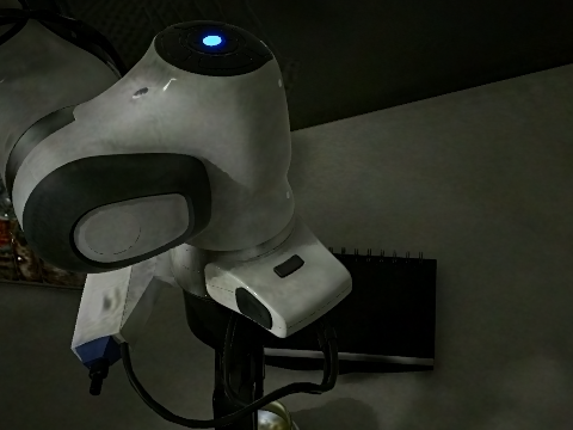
In the depth comparison of the spot at pixel (530, 323) and the spot at pixel (22, 133), the closer one is the spot at pixel (22, 133).
The spot at pixel (207, 339) has a depth from the camera of 31.8 inches.
Relative to the camera, the spot at pixel (530, 312) sits at a depth of 43.0 inches.
Along the optical axis, the spot at pixel (296, 97) is offset behind the spot at pixel (14, 202) by 32.0 inches.
From the viewpoint of this photo, the spot at pixel (122, 392) is 40.5 inches away.
The spot at pixel (530, 323) and the spot at pixel (14, 202) are 22.2 inches apart.
